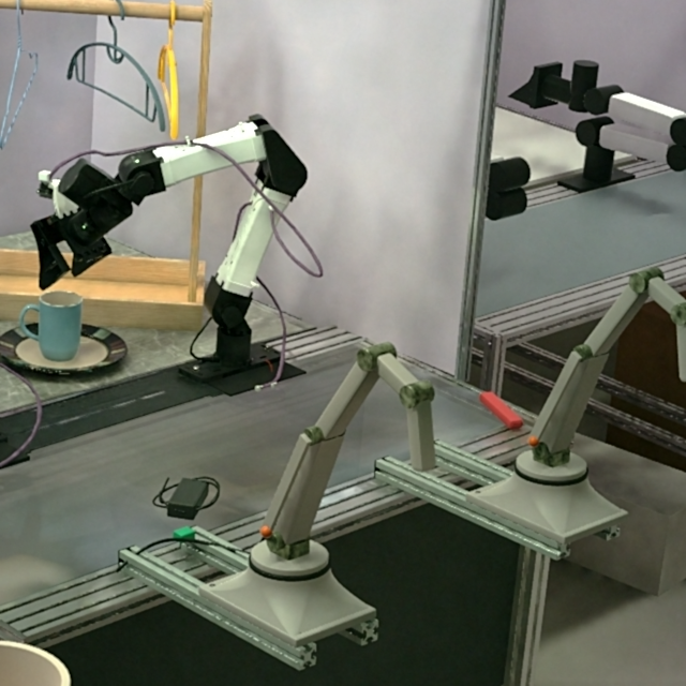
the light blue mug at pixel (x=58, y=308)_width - 0.11m
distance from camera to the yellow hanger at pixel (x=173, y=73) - 3.99m
